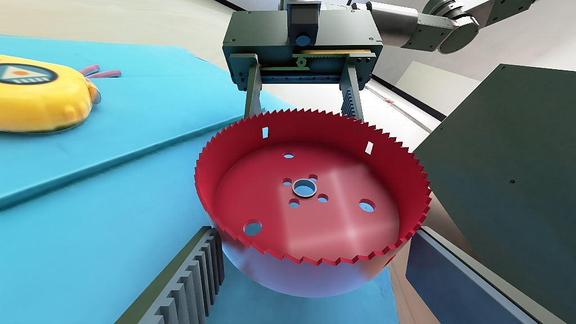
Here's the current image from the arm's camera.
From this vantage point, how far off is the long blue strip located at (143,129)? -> 18.5 centimeters
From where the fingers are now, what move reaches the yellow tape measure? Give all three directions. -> 18.5 centimeters to the left, 6.4 centimeters up and 7.6 centimeters forward
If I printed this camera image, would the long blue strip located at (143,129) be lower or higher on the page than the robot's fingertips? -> higher
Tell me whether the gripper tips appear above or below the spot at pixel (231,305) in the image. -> above
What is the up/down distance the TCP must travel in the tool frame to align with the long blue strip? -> 4.6 centimeters up
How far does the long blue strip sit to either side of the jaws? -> 15.8 centimeters to the left
